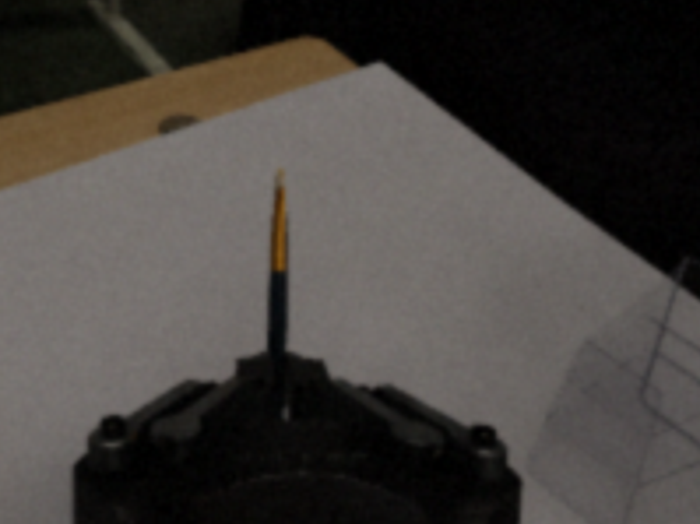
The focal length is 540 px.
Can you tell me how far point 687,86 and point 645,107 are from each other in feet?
0.287

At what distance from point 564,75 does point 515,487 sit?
145.5 centimetres

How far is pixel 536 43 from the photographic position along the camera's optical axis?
1413 mm

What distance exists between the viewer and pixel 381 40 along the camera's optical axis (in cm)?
170.8

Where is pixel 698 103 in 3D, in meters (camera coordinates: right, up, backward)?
(0.715, 0.358, -1.319)

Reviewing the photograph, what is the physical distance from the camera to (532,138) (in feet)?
4.953

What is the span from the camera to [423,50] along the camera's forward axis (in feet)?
5.284

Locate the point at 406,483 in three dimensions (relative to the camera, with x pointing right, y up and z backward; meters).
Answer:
(0.008, -0.043, -0.115)

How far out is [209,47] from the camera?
1.725 metres

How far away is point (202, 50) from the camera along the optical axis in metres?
1.700

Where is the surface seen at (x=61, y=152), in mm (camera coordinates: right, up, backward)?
(-247, 92, -405)

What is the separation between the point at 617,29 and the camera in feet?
4.266

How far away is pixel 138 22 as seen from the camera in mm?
1689

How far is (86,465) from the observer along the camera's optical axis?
0.348 ft
